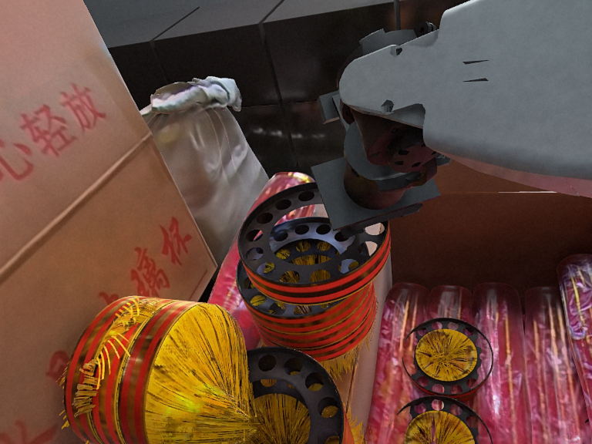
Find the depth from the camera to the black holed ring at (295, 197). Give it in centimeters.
50.2

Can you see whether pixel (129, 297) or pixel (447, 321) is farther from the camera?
pixel (447, 321)

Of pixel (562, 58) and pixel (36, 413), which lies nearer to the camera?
pixel (562, 58)

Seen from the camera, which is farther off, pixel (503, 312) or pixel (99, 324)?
pixel (503, 312)

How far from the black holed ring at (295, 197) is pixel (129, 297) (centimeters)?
22.9

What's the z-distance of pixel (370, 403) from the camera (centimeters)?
73.5

